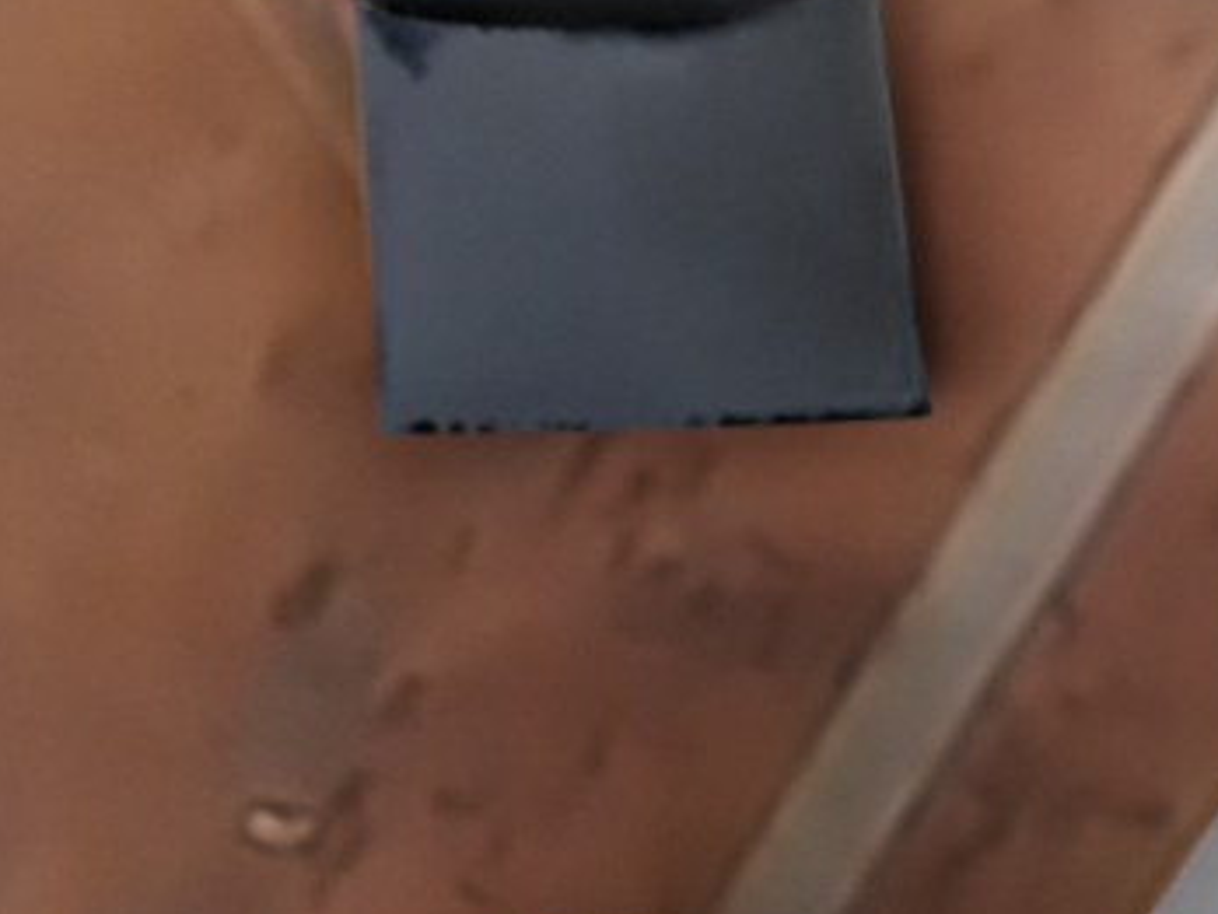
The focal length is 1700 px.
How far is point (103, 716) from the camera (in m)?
0.142
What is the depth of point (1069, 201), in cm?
13.0
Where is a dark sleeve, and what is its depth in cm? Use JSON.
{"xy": [547, 208], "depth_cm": 11.2}
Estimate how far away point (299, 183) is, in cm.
13.1
